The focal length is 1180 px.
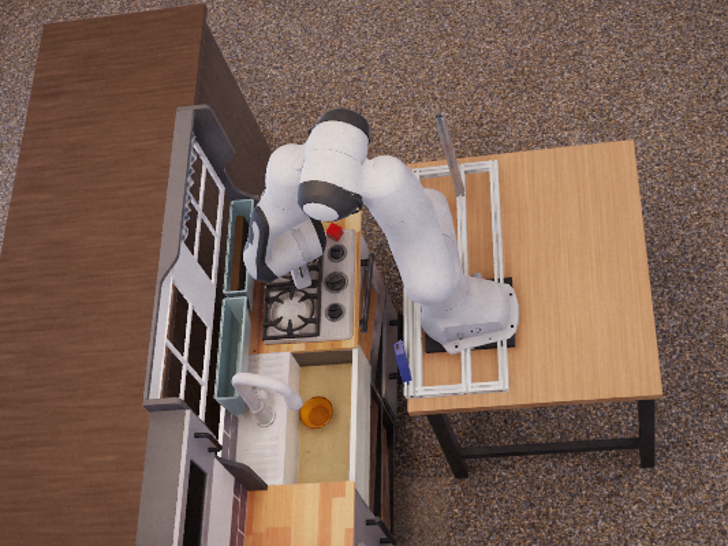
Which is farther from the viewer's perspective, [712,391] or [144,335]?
[712,391]

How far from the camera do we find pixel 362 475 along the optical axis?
2.673 meters

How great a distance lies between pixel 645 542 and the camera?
2.903 meters

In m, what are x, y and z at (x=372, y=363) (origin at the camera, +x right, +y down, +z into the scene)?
(0.021, 0.233, 3.026)

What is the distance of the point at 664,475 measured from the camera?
297.0 centimetres

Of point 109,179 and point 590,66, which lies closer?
point 109,179

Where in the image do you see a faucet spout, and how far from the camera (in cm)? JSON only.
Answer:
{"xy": [282, 388], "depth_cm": 246.4}

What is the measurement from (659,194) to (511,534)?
1063 mm

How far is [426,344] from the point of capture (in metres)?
2.674

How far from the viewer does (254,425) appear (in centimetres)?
269.2

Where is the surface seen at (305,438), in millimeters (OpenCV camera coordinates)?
(-137, 387, 2756)

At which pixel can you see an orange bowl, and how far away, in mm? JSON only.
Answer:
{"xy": [320, 412], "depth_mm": 2772}

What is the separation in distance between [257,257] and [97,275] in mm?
538

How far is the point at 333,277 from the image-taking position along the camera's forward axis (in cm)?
278.9

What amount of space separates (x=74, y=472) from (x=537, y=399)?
1.019 metres

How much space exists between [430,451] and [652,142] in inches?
44.08

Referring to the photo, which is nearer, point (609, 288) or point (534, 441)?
point (609, 288)

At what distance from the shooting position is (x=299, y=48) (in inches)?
152.92

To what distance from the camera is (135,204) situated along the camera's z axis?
2.874 meters
